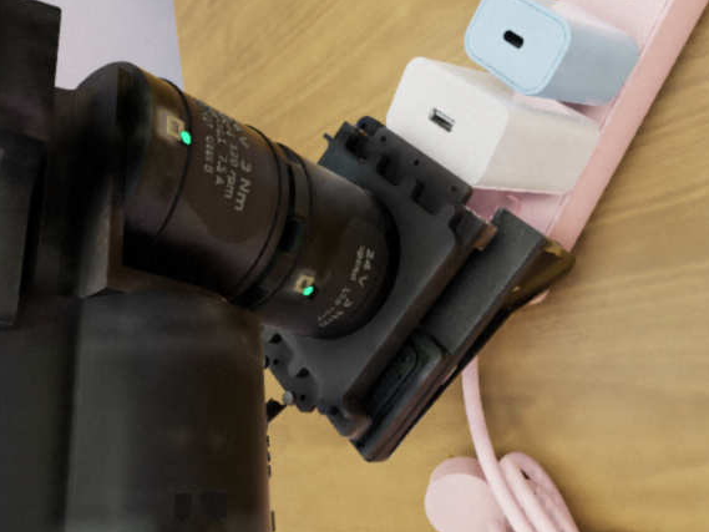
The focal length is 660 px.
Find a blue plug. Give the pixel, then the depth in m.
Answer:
(582, 56), 0.222 m

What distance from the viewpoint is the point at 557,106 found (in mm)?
255

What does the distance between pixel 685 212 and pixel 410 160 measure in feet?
0.36

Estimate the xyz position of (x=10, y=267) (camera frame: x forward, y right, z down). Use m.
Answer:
(0.127, -0.068, 0.000)

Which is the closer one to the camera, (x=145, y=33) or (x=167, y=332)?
(x=167, y=332)

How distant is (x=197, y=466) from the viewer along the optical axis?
13.2cm

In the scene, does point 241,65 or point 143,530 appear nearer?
point 143,530

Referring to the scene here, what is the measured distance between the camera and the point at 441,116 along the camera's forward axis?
24.2cm

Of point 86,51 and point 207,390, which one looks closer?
point 207,390

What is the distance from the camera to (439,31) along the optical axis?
353mm

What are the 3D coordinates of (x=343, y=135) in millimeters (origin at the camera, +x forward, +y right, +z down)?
(256, -4, -51)

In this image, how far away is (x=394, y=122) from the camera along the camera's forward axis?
0.846 feet

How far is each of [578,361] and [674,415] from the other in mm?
43

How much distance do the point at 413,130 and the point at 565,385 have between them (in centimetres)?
13.9

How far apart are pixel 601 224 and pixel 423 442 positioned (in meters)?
0.16

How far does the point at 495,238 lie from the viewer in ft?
0.76

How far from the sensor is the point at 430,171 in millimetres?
234

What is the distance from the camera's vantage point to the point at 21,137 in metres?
0.12
